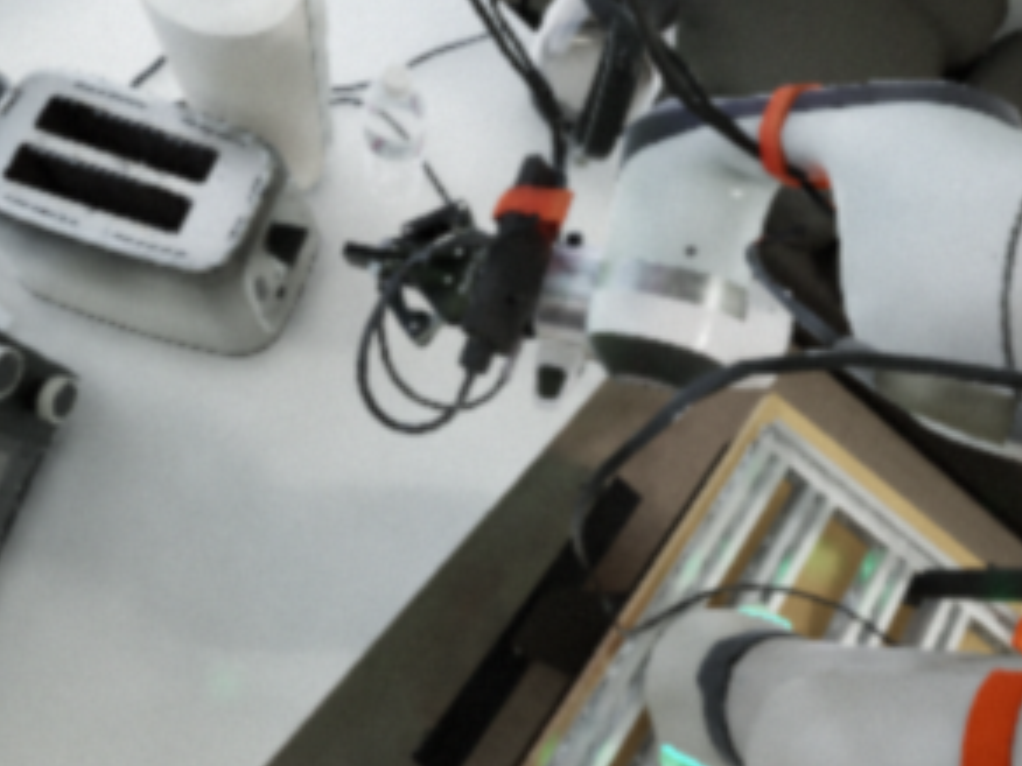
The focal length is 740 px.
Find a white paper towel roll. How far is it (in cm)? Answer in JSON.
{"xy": [257, 64], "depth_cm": 58.9}
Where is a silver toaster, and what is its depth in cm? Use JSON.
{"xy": [75, 148], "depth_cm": 59.9}
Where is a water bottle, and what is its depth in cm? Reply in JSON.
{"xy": [397, 180], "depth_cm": 79.0}
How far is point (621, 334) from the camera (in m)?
0.43
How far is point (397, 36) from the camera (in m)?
0.91
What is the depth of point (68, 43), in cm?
81.4
